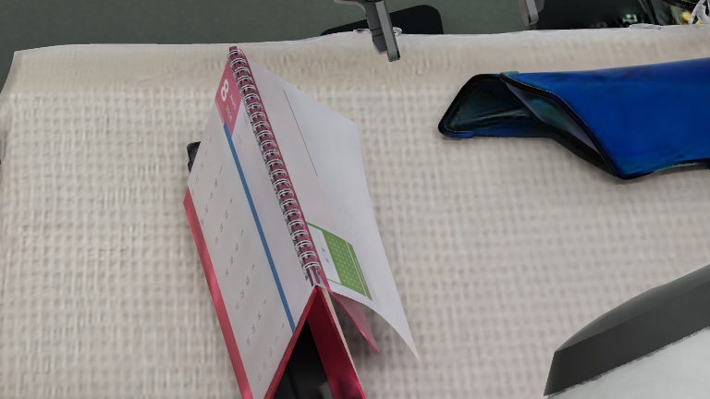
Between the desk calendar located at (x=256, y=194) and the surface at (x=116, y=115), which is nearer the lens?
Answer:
Comparing the surface at (x=116, y=115) with the desk calendar located at (x=256, y=194), the nearer to the camera is the desk calendar located at (x=256, y=194).
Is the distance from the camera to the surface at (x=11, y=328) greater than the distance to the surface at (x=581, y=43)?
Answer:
No
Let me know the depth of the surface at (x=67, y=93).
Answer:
The surface at (x=67, y=93) lies at roughly 1149 mm from the camera.
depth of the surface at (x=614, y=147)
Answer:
The surface at (x=614, y=147) appears at a camera distance of 1087 mm.
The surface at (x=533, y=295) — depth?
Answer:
Measured from the camera, the surface at (x=533, y=295) is 1043 mm away.
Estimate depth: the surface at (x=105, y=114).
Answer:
Measured from the camera, the surface at (x=105, y=114) is 1136 mm away.
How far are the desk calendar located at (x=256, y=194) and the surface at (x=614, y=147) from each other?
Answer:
The real-world distance between the desk calendar located at (x=256, y=194) and the surface at (x=614, y=147) is approximately 304 mm.
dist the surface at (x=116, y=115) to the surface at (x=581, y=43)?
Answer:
The estimated distance from the surface at (x=581, y=43) to the surface at (x=116, y=115) is 392 mm.
